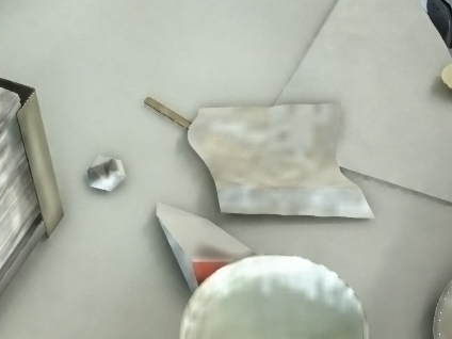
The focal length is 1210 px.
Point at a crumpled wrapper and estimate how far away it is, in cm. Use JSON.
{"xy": [111, 171], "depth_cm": 78.5}
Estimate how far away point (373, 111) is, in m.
0.815
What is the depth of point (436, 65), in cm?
84.2
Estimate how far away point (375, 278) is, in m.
0.720
